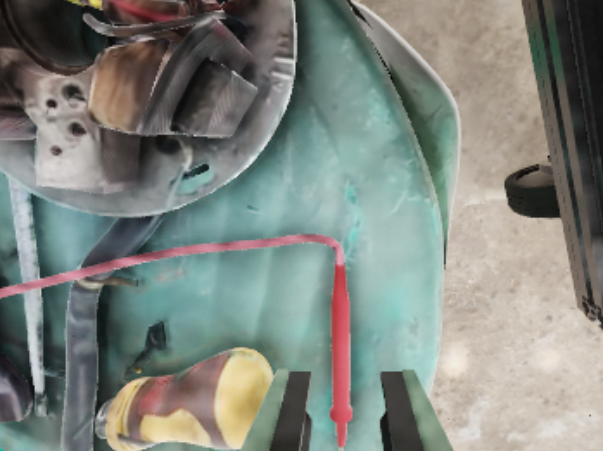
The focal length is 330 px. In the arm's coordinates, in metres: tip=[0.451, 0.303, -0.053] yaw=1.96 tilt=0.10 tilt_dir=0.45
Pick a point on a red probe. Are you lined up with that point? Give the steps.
Red probe: pixel (339, 337)
Where the gripper would land: (345, 357)
Error right in the picture ≈ -0.002 m
Error up in the picture ≈ 0.008 m
Picture right, in the arm's axes = (cos(yaw), sin(yaw)) = (cos(1.96), sin(1.96)) = (-0.379, 0.925)
Picture up, in the arm's axes = (-sin(yaw), cos(yaw)) = (-0.925, -0.379)
Move = error right × picture right + error up × picture up = -0.002 × (-0.379, 0.925) + 0.008 × (-0.925, -0.379) = (-0.007, -0.005) m
Goal = tip + move = (0.451, 0.303) + (-0.007, -0.005) = (0.444, 0.298) m
Length of the move = √((-0.007)² + (-0.005)²) = 0.009 m
Lined up (within 0.02 m)? 0.009 < 0.02, so yes
